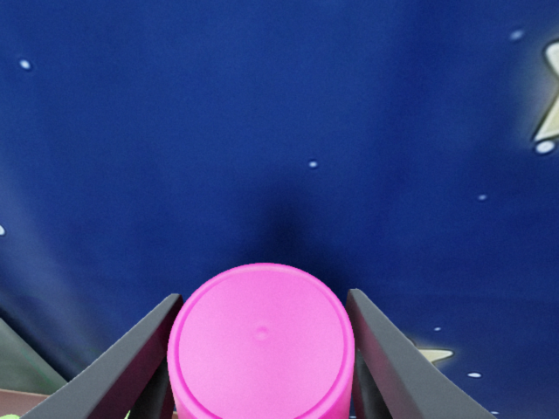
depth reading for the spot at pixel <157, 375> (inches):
3
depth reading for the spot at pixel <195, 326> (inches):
3
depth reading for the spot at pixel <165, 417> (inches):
3
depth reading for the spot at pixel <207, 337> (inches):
3
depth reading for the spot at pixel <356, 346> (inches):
3
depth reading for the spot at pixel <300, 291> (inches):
3
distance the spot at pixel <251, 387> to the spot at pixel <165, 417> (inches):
1
